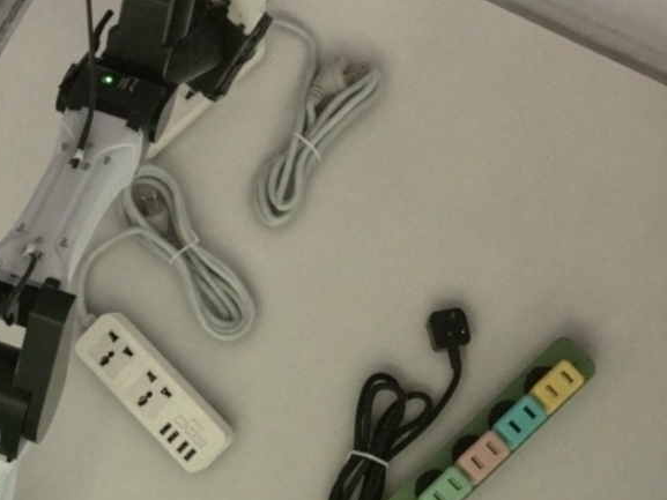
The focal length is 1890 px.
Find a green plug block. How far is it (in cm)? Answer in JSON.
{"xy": [447, 486], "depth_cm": 160.7}
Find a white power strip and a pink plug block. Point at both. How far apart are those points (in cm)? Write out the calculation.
White power strip: pixel (186, 418), depth ~ 166.3 cm
Pink plug block: pixel (484, 459), depth ~ 161.3 cm
Difference across the image ~ 25.6 cm
Depth difference = 166.3 - 161.3 = 5.0 cm
Distance = sqrt(difference across the image**2 + depth difference**2) = sqrt(25.6**2 + 5.0**2) = 26.1 cm
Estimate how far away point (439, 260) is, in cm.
174.3
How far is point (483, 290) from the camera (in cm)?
173.4
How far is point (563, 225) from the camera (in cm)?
175.1
